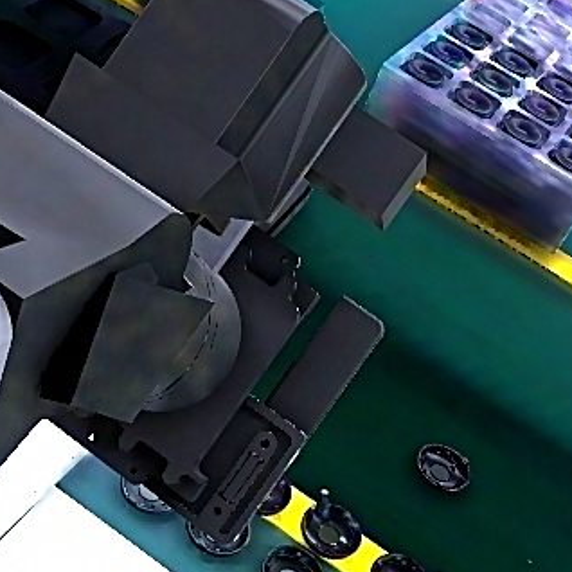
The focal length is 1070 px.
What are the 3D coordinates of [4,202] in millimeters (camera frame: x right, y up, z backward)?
(-52, 15, -199)

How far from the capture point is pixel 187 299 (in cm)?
23.8

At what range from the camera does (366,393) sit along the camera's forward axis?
2.747 ft

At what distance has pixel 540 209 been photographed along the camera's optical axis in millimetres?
1042

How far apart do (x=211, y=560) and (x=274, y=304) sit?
35.1 centimetres

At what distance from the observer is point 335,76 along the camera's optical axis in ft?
0.934

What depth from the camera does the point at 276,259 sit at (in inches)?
15.04

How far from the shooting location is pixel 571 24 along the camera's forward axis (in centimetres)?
129.4

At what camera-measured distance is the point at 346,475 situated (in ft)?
2.522

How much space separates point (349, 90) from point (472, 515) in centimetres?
55.0

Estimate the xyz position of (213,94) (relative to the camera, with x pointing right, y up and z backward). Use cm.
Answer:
(-1.8, 4.6, -25.9)

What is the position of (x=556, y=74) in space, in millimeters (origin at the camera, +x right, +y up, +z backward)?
(292, 227, -1165)

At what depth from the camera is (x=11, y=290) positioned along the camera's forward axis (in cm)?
17.5

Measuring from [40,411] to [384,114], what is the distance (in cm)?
89.1

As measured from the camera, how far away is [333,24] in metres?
1.259
